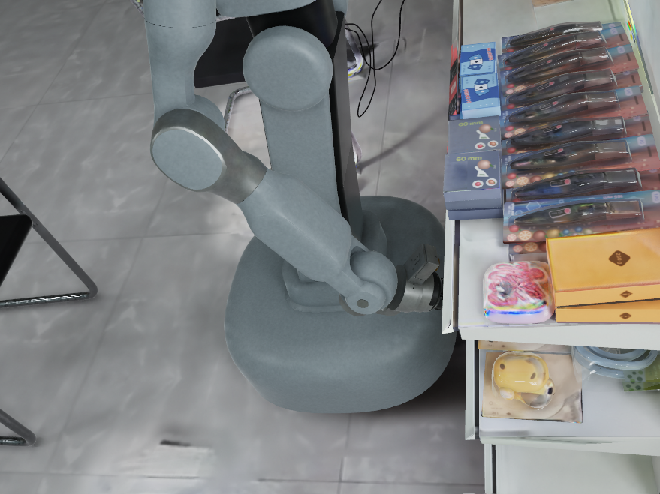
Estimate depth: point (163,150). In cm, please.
89.3
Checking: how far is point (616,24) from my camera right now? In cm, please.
121.0
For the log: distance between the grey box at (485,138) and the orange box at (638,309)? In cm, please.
35.3
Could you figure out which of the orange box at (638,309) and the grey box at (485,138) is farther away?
grey box
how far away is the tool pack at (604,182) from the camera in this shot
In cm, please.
89.3
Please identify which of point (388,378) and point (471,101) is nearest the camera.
point (471,101)
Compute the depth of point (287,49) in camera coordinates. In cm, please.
103.2
